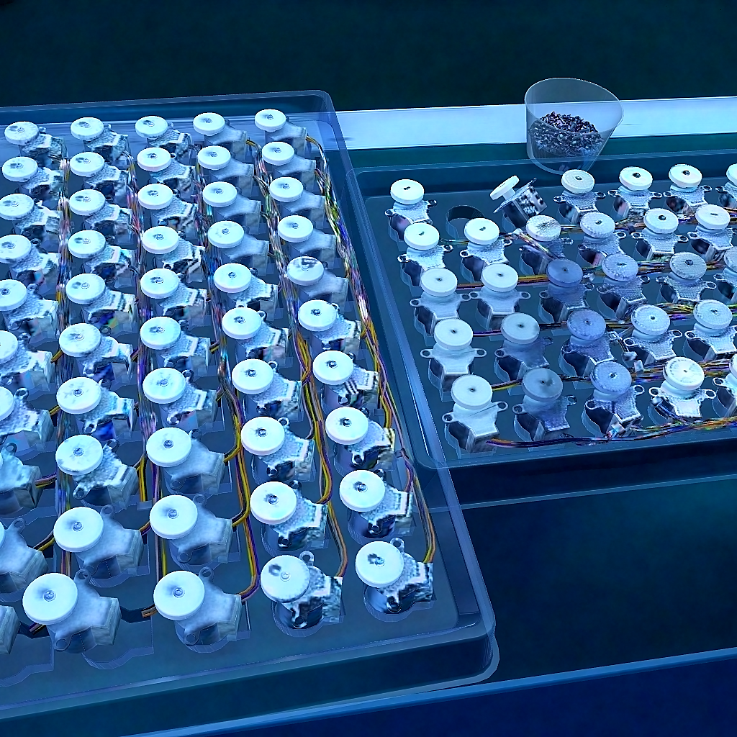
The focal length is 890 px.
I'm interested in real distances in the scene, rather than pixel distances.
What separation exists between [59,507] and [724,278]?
16.30 inches

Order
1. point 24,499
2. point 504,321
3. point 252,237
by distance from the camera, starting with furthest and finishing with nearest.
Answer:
1. point 252,237
2. point 504,321
3. point 24,499

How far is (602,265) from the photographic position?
0.550 m

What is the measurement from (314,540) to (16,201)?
0.292m

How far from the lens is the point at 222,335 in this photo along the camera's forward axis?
0.504 metres

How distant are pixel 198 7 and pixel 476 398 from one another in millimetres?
525

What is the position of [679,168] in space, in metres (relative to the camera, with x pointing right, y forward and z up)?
(0.217, 0.619, 0.140)

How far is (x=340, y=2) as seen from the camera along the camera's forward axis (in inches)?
32.64

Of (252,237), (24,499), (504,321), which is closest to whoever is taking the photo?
(24,499)

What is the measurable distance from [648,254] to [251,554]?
331 millimetres

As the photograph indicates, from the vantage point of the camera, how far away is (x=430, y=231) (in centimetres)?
55.7

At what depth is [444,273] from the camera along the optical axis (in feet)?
1.745

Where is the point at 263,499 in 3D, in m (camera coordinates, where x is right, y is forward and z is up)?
(-0.050, 0.420, -0.062)

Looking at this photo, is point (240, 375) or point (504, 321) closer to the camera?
point (240, 375)

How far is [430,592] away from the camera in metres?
0.406

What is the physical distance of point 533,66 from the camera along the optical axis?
774 millimetres

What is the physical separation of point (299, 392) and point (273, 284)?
0.085 metres

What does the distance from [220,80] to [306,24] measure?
12.2 centimetres

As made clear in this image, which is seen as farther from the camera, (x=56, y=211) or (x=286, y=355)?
(x=56, y=211)

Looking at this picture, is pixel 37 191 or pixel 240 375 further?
pixel 37 191

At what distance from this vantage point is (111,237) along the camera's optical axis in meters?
0.550

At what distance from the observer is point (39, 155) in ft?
1.978

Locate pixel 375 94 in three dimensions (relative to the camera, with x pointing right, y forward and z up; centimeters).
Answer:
(0.6, 72.9, 22.5)
